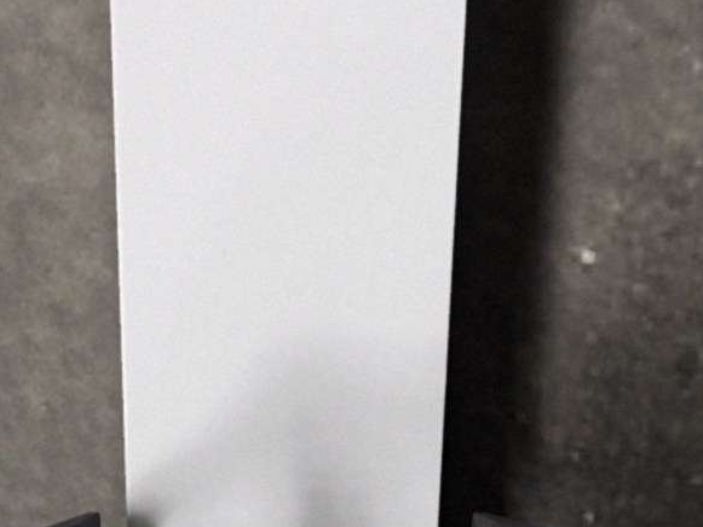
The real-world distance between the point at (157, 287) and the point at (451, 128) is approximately 7.0 cm.
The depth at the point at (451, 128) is 13.2 cm.
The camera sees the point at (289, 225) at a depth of 13.5 cm.
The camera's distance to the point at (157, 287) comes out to 13.7 cm.
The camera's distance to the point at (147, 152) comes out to 13.3 cm.
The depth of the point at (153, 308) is 13.8 cm.
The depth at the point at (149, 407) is 14.1 cm.
